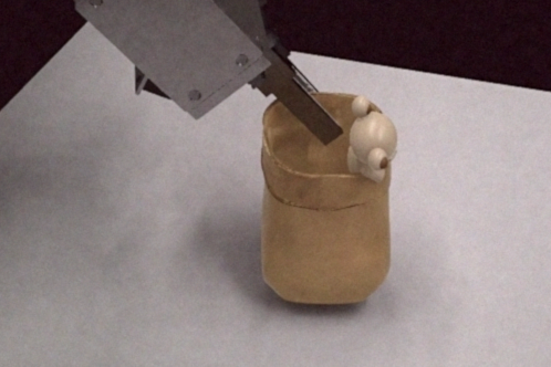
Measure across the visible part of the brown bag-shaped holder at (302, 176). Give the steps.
Actual span ≈ 10.7 cm
Edge pixels: (329, 92), (329, 303)
Span in the image = 303 - 92 = 211 px
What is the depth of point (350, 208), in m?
0.499
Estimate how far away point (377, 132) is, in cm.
47.9
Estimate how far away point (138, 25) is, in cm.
42.8
